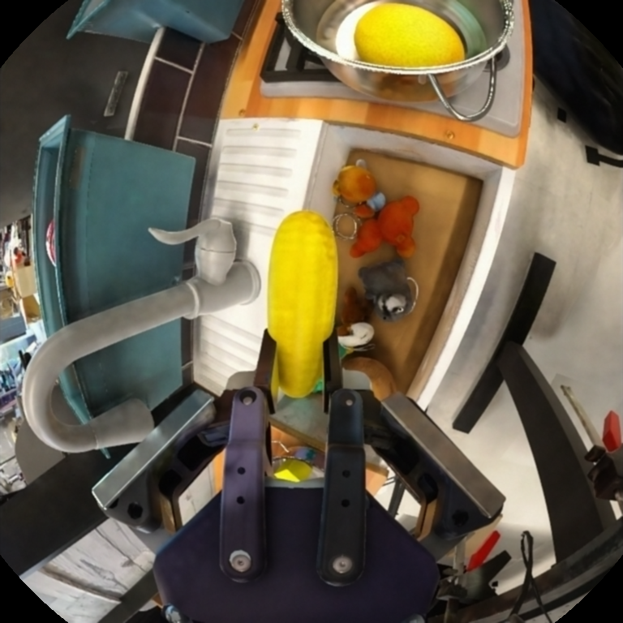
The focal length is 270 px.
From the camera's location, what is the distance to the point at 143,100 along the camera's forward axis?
0.140m

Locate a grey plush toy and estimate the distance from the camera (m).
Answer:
[394, 298], 0.249 m

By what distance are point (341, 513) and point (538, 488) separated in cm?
135.7

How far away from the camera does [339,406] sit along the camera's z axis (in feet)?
0.298

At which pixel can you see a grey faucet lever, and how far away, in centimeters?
(214, 238), 19.0 centimeters

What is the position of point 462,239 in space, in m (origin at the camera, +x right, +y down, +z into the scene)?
(0.155, -0.074, 0.244)

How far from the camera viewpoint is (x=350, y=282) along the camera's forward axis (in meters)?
0.320

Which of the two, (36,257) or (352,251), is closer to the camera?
(36,257)

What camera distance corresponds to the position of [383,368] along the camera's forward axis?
286 millimetres

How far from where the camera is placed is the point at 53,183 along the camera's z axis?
0.131 m

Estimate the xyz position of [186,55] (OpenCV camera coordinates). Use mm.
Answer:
(-109, -224, 145)

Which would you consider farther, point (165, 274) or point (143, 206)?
point (165, 274)

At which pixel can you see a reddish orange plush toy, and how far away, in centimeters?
(372, 234), 24.9 centimeters

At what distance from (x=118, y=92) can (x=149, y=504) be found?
0.406 m

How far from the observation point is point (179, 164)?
173 mm

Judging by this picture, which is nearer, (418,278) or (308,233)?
(308,233)

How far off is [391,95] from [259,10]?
0.764 feet

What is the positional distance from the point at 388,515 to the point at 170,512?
7.3 centimetres

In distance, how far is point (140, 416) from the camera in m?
0.172

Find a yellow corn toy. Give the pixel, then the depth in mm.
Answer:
(295, 249), 113 mm

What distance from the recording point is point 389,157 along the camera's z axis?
0.834ft
